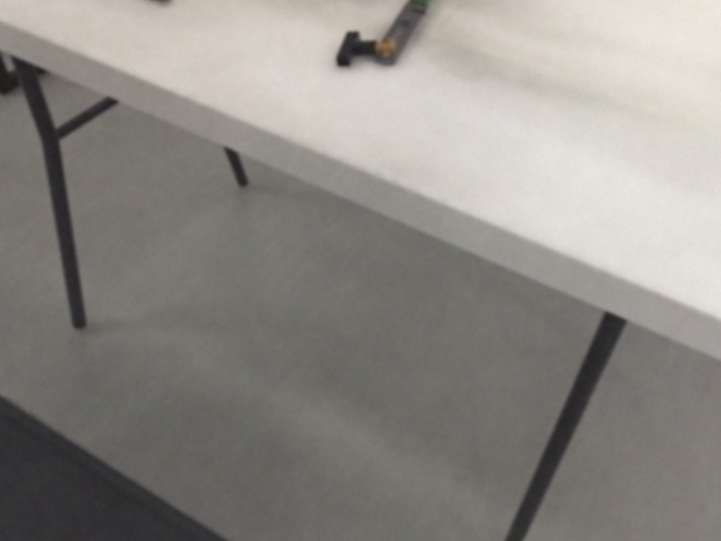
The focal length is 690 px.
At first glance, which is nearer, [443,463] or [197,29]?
[197,29]

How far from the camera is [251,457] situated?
3.831 ft

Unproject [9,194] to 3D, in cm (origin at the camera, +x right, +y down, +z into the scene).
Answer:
(-77.0, -17.0, 158.0)

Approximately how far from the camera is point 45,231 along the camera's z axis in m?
1.51

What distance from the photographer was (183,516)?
0.84 m

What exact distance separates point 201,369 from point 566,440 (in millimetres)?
703

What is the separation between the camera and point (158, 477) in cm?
114.5

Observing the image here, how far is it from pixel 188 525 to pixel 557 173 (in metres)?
0.61

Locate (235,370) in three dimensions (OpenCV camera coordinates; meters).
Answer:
(-0.224, 0.181, 1.279)

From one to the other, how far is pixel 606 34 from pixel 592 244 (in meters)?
0.30

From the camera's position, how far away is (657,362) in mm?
1293

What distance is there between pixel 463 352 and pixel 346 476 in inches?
12.95

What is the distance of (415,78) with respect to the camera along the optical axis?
0.58 m

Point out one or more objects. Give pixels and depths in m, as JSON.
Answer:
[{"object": "long flat bar", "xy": [421, 0], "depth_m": 0.658}, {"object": "handle", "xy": [354, 40], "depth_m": 0.602}]

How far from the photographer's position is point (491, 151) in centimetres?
52.1

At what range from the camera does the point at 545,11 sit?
672 mm

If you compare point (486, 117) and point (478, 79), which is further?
point (478, 79)
